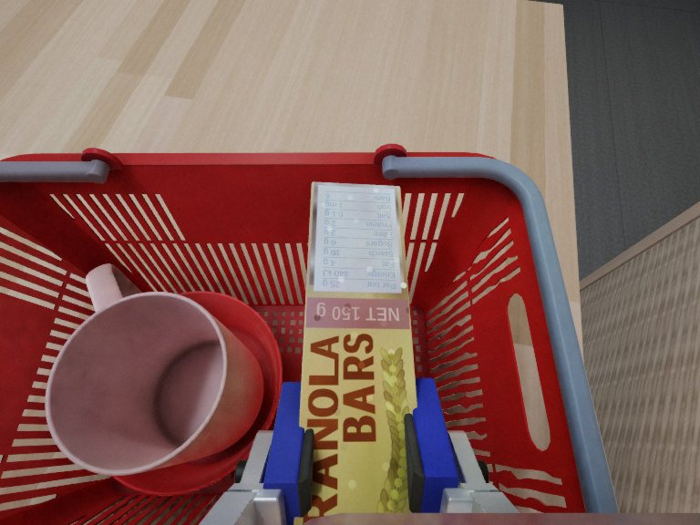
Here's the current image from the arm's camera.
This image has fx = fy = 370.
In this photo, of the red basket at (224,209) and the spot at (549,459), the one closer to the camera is the spot at (549,459).
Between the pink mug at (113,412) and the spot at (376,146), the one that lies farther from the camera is the spot at (376,146).
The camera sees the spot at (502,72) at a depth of 0.410m.
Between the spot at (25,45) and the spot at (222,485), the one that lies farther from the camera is the spot at (25,45).
